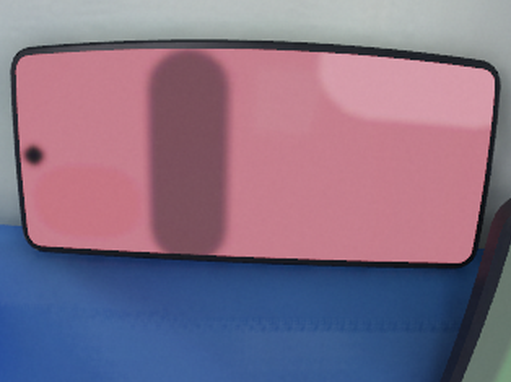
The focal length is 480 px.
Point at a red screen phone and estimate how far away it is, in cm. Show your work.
Pixel: (90, 184)
Opposite edges: (248, 263), (256, 40)
Apparent size = sqrt((256 - 248)^2 + (263 - 40)^2) = 223 px
Real size: about 7.4 cm
Distance from the camera = focal length * real size / apparent size = 480 * 7.4 / 223 = 15.9 cm
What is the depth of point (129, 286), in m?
0.161
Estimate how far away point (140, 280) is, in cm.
16.2
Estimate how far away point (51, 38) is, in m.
0.149
